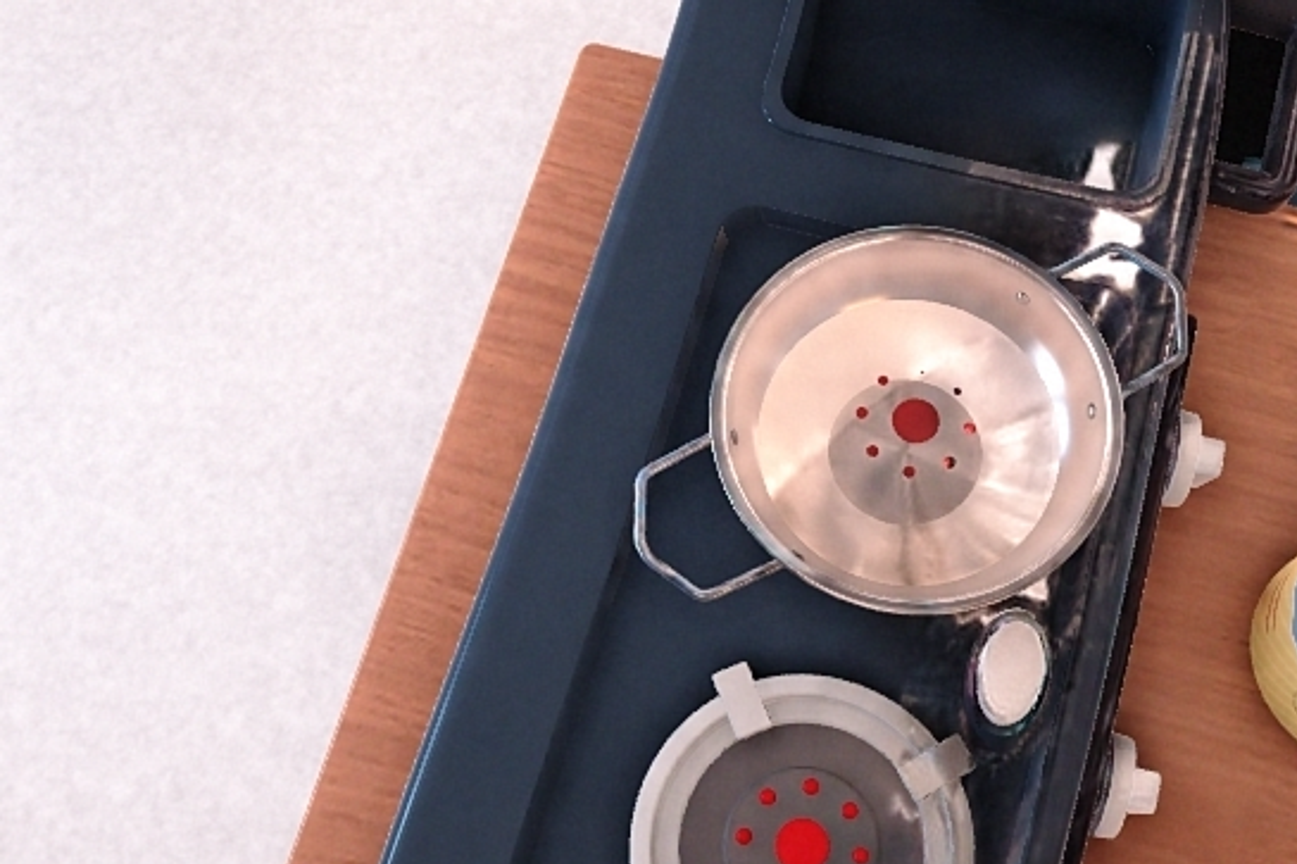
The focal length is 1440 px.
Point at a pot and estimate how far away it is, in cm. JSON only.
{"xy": [793, 377], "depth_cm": 37.0}
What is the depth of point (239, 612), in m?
1.104
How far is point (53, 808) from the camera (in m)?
1.062
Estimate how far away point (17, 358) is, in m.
1.169
